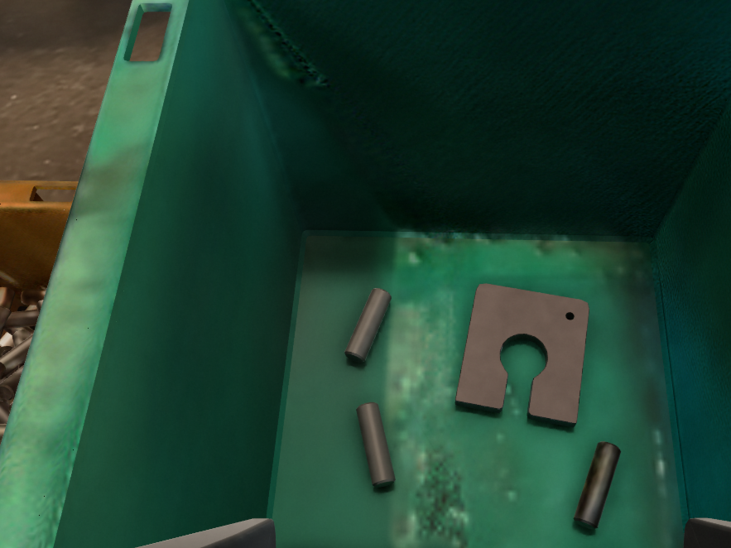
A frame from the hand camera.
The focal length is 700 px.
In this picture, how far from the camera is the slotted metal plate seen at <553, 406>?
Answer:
278 mm
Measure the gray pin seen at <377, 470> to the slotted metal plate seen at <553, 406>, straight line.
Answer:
76 mm
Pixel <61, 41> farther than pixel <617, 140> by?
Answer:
400 mm
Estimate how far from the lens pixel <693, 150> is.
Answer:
264 mm
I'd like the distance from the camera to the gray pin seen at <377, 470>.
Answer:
271 mm
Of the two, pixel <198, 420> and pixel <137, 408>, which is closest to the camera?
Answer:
Pixel <137, 408>
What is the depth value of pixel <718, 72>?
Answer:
231 mm
